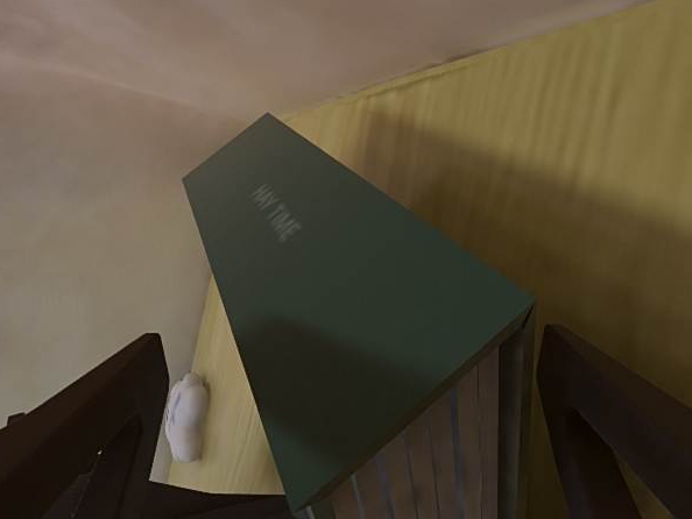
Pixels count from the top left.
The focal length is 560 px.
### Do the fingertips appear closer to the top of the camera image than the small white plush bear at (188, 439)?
Yes.

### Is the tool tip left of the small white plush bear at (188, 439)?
No.

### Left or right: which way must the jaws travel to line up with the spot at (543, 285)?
right

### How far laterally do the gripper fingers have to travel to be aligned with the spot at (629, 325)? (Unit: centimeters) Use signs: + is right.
+5.9

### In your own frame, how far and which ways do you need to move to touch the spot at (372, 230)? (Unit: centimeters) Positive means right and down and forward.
[+0.5, -1.7, +1.8]

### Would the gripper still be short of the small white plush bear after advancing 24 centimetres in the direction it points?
No.

